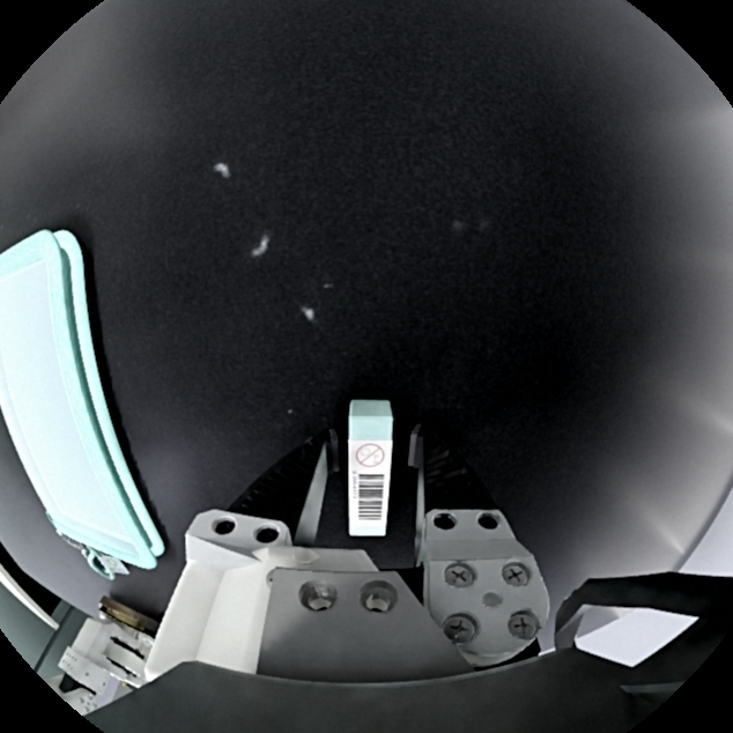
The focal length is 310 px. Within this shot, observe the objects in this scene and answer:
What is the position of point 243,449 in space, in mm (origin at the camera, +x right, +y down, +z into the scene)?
(-53, 36, 124)

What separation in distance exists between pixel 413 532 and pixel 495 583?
0.374ft

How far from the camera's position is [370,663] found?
0.024 meters

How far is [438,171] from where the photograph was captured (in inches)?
3.59

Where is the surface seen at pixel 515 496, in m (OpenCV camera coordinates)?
(0.075, 0.066, 0.135)

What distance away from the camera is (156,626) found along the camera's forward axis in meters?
0.181

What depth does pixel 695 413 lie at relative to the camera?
126 mm

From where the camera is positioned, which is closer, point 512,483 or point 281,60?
point 281,60

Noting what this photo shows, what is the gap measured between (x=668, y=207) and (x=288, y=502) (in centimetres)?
20.9

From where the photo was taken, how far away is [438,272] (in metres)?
0.102

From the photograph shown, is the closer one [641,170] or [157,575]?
[641,170]

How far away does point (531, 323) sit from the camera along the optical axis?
0.354 feet

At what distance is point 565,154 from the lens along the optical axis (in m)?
0.086

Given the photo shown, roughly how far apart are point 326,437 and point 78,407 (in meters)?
0.123

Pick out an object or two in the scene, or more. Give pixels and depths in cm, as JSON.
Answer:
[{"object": "teal pouch", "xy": [66, 408], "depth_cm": 10.1}, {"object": "white eraser", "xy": [367, 456], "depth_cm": 10.7}]

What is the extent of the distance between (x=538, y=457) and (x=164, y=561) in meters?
0.246

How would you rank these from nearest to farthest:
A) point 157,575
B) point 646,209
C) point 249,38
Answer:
point 249,38, point 646,209, point 157,575

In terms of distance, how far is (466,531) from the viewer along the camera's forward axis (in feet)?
0.181
